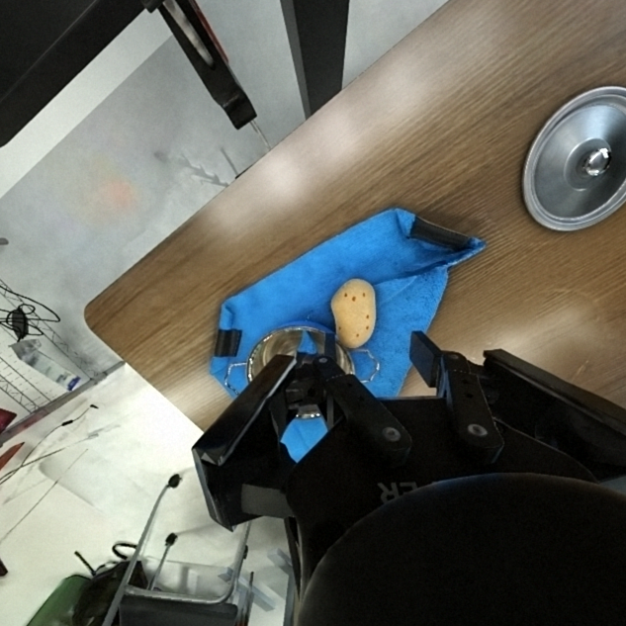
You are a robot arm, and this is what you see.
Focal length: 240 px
The range from the camera to the silver pot lid near <591, 177> is 7.2 inches.
The estimated depth of the point at <207, 223> from the camera is 8.7 inches.
The estimated distance from the silver pot lid near <591, 177> to the potato near <347, 313> is 9.0 inches.
A straight line from the point at <427, 426> to the point at <568, 353> would be 11.1 inches long.
Depth comparison of the point at <14, 311> and the point at <506, 298>: the farther is the point at <14, 311>.
